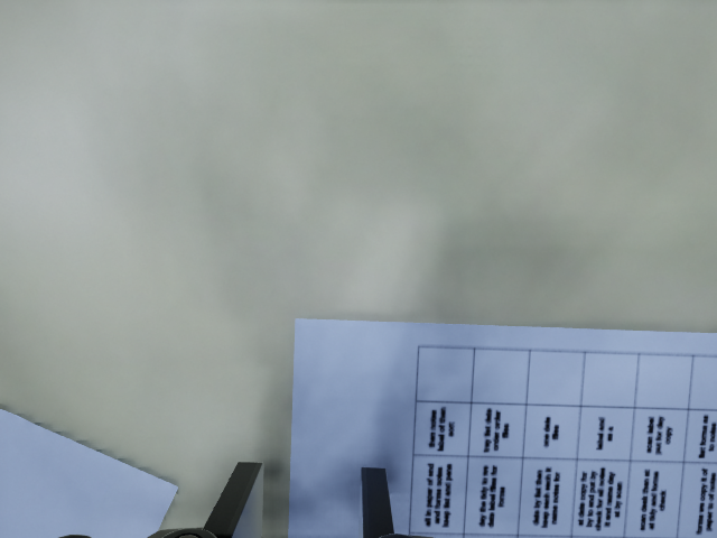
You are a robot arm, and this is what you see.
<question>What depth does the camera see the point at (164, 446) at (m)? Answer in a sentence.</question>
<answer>The range from the camera to the point at (164, 446) is 0.163 metres.</answer>
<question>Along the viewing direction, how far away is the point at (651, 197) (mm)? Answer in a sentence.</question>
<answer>In this image, the depth of the point at (651, 197) is roughly 161 millimetres.</answer>
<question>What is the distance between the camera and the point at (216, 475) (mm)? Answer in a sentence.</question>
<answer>The point at (216, 475) is at a depth of 164 millimetres.</answer>
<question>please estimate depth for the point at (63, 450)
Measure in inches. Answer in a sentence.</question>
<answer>The distance between the lens and the point at (63, 450) is 6.3 inches.</answer>
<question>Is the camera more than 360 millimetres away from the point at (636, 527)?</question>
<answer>No</answer>
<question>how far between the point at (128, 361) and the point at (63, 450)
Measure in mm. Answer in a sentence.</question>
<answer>A straight line from the point at (128, 361) to the point at (63, 450) would be 31 millimetres long.</answer>
